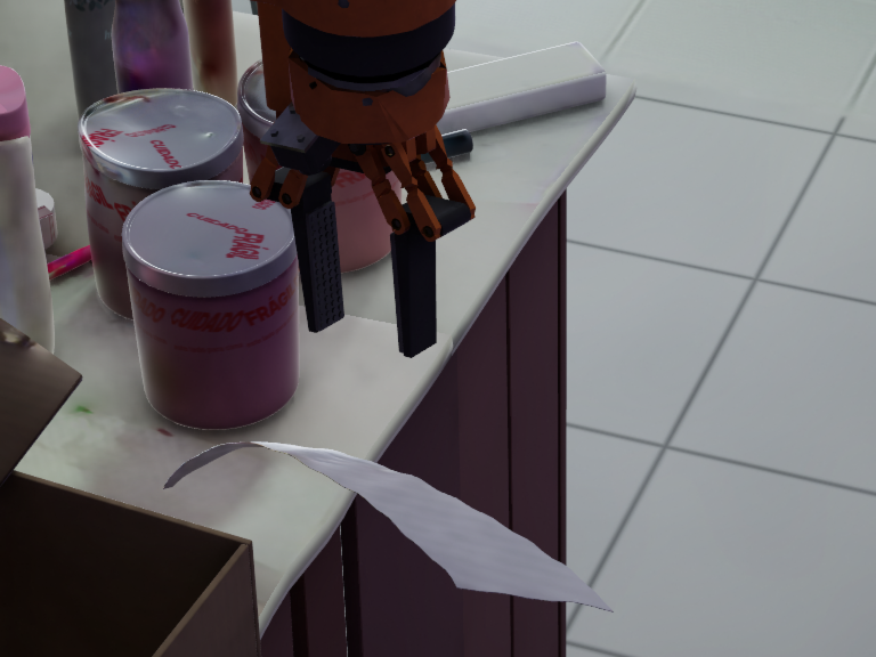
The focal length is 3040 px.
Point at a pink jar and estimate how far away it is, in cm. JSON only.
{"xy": [188, 311], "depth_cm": 169.2}
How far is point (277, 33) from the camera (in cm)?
143.2
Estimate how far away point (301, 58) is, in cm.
111.9
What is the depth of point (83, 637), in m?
1.547
